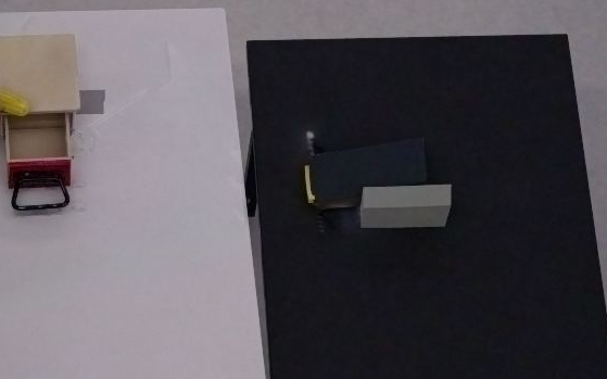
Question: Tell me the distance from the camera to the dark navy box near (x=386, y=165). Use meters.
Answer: 4.55

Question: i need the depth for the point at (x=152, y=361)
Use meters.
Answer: 4.33

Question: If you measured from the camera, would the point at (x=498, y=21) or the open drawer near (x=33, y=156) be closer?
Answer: open drawer near (x=33, y=156)

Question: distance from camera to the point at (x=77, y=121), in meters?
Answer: 4.53

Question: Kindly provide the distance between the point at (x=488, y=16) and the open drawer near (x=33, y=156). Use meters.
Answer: 1.43

